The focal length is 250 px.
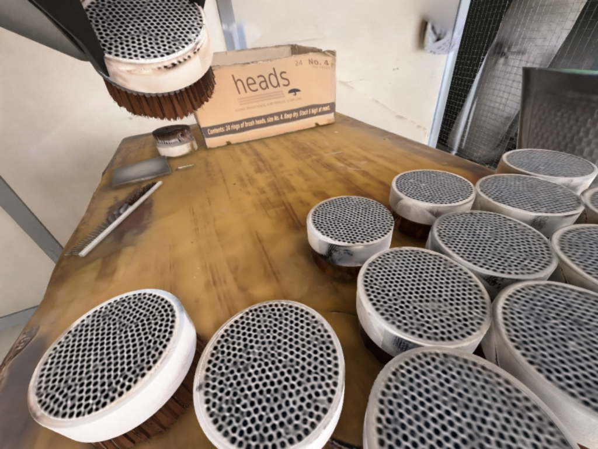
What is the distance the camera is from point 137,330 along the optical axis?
6.41 inches

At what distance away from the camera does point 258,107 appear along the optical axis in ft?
1.88

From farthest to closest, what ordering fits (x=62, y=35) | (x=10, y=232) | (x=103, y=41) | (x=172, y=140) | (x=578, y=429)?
(x=10, y=232), (x=172, y=140), (x=62, y=35), (x=103, y=41), (x=578, y=429)

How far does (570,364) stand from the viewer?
0.12m

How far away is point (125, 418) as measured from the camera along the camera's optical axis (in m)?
0.13

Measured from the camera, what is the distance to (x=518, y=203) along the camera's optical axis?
0.24 meters

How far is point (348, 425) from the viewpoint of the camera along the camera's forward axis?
155 mm

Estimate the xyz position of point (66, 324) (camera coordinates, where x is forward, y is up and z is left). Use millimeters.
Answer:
(232, -92, 215)

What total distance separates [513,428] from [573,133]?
1.05 m

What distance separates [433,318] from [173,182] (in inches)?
18.03

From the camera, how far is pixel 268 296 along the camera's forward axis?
237 millimetres

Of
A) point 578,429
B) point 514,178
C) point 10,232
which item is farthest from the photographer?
point 10,232

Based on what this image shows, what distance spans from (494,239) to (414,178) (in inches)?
4.61

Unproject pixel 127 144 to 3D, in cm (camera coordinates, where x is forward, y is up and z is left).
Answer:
(67.5, 21.5, 46.2)

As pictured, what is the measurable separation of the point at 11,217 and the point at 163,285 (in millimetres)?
1147

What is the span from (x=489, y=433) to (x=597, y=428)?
4.8 centimetres

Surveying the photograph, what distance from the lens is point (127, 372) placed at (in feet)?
0.47

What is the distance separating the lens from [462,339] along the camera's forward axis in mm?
142

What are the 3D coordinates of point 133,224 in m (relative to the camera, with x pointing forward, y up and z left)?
(0.358, 0.000, 0.236)

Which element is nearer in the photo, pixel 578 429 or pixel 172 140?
pixel 578 429

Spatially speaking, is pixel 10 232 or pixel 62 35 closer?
pixel 62 35

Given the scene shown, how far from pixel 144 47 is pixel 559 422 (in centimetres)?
29.6
